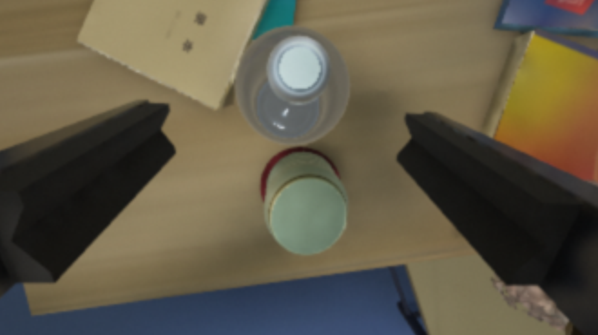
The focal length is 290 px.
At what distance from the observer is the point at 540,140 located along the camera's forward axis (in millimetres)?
318

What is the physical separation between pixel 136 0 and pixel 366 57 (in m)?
0.232

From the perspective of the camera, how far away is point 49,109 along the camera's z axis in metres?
0.311

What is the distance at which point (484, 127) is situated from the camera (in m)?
0.331

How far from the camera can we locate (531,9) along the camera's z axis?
30.2 centimetres

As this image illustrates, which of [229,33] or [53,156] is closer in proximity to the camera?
[53,156]

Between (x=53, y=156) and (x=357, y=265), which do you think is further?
(x=357, y=265)

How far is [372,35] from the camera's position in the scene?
1.043ft

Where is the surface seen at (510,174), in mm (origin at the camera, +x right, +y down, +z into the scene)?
(46, 2, 63)

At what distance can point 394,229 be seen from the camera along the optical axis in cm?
34.7

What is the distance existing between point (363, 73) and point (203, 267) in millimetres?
288

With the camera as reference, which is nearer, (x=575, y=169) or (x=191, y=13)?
(x=191, y=13)

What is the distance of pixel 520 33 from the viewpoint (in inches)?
12.83

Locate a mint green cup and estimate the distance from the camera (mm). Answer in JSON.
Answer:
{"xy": [323, 200], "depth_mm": 220}

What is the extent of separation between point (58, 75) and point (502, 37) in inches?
19.05

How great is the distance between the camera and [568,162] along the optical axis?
0.320 metres

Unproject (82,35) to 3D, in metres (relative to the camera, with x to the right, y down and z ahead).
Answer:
(-0.200, -0.122, 0.269)

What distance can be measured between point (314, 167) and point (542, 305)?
0.197m
